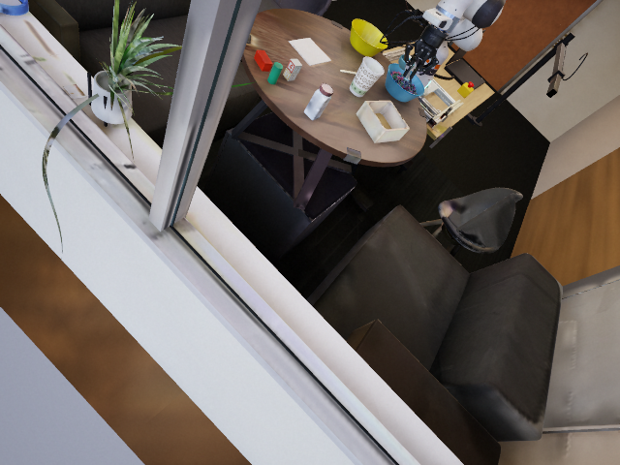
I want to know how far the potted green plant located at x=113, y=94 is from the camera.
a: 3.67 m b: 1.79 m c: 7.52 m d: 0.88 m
d

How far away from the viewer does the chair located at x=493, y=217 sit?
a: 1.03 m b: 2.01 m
b

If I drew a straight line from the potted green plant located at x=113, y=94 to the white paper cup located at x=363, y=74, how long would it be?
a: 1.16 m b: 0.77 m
b

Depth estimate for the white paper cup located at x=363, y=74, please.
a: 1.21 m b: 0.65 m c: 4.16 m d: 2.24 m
a

